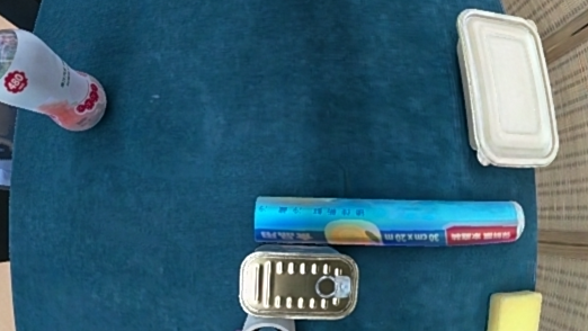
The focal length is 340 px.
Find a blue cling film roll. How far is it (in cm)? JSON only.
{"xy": [450, 216], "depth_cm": 30.4}
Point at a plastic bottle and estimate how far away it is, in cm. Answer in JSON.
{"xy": [80, 104], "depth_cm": 32.4}
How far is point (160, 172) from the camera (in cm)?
36.9
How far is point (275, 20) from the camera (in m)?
0.38
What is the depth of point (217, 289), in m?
0.35
